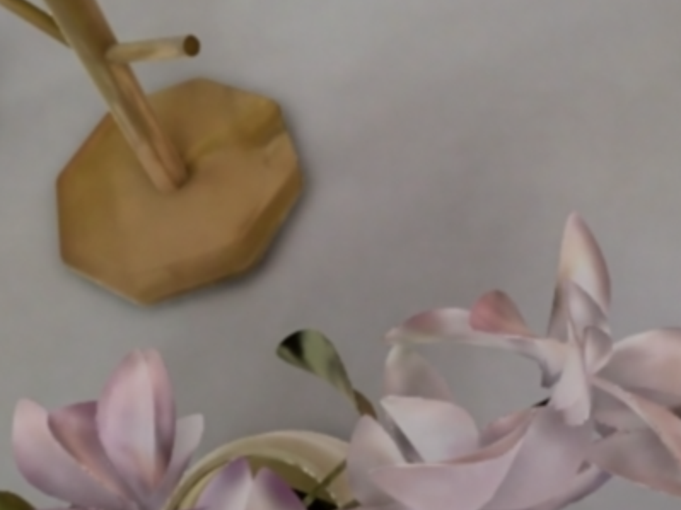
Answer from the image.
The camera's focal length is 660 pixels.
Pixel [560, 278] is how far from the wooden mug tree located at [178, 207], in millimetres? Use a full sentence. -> The segment joining the wooden mug tree located at [178, 207] and pixel [560, 278] has a length of 278 millimetres.
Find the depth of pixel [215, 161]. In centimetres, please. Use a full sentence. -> Relative to the camera, pixel [215, 161] sits at a depth of 40.3 centimetres.
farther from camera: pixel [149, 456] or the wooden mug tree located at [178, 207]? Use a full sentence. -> Measured from the camera, the farther of pixel [149, 456] and the wooden mug tree located at [178, 207] is the wooden mug tree located at [178, 207].
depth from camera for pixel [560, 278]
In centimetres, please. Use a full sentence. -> From where the picture was taken, pixel [560, 278] is about 15.8 centimetres away.
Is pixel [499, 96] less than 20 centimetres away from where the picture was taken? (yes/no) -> No
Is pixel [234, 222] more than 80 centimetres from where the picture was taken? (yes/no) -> No
